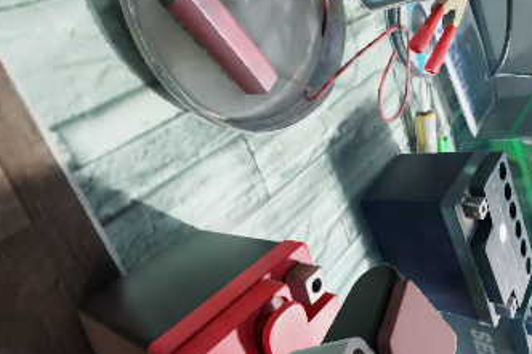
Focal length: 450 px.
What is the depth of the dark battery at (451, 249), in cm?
34.0
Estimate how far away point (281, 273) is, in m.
0.18
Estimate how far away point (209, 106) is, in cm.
24.9
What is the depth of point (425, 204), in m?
0.31
